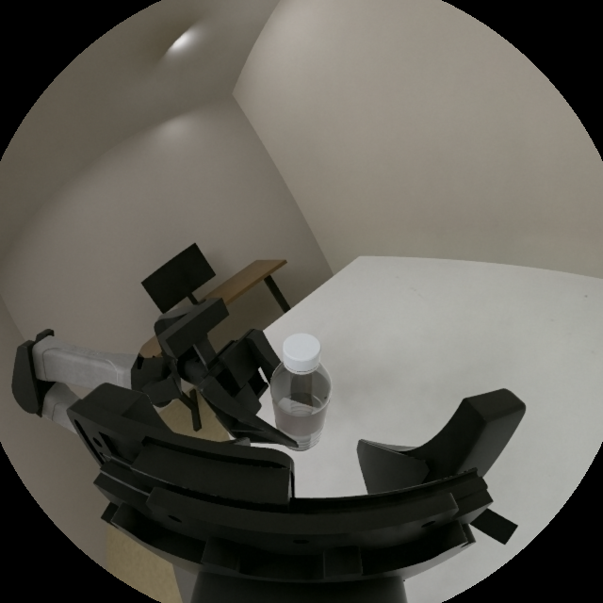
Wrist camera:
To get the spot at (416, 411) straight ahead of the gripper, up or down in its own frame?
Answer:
down
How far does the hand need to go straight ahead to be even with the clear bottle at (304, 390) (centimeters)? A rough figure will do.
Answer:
4 cm
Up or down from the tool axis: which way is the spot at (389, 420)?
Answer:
down
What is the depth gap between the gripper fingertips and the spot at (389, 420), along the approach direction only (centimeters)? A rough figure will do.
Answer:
16 cm
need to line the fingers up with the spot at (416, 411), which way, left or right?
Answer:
right
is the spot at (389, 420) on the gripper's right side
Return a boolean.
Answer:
true
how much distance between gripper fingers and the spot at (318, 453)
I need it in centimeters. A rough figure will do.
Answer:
25 cm
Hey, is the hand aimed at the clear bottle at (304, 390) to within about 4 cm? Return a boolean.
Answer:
true
